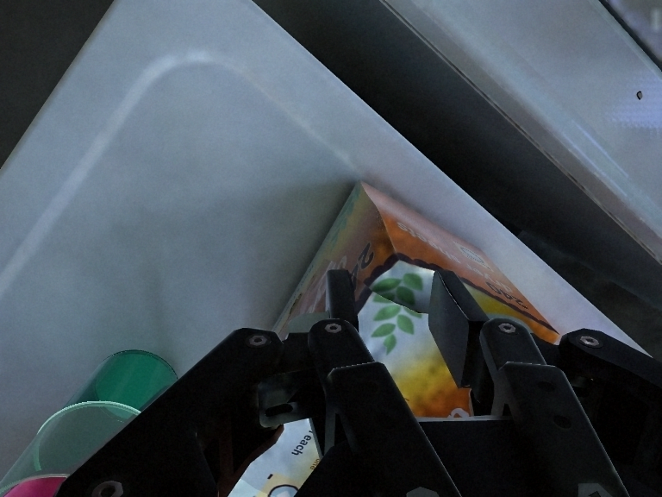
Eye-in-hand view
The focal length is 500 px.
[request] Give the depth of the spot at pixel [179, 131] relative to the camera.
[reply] Roughly 32.9 centimeters.
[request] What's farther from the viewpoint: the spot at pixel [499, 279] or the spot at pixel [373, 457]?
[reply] The spot at pixel [499, 279] is the farther one.
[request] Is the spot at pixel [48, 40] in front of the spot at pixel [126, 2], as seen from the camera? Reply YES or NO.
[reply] NO.
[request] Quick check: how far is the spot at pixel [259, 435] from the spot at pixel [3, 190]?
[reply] The distance is about 29.5 centimeters.
